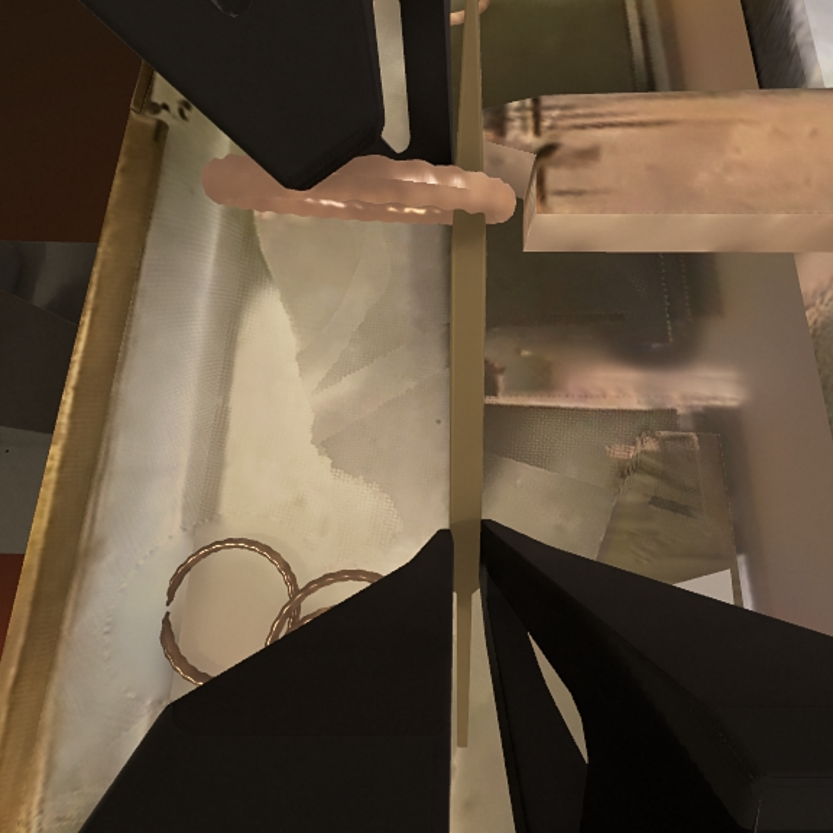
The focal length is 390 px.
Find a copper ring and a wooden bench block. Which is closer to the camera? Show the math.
Copper ring: at (394, 195), depth ≈ 5.1 cm
Wooden bench block: at (764, 142), depth ≈ 7.7 cm
Compare the depths: 5.1 < 7.7
Closer to the camera: copper ring
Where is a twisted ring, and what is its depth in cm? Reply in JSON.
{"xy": [324, 580], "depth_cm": 14.5}
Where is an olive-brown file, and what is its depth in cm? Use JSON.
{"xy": [463, 292], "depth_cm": 8.0}
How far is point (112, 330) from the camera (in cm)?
14.9
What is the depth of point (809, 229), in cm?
7.8
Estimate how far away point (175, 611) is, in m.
0.156
